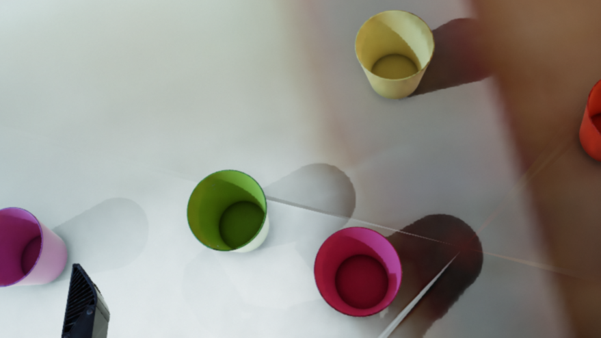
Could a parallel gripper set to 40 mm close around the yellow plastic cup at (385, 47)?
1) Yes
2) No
2) No
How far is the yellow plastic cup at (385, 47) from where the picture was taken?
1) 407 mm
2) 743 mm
2) 743 mm
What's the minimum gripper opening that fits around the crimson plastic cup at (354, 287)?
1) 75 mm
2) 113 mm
1) 75 mm
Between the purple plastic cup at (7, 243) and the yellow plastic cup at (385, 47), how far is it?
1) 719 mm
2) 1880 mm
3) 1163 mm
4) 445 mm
4) 445 mm
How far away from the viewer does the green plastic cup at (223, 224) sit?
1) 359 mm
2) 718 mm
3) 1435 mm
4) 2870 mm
2) 718 mm
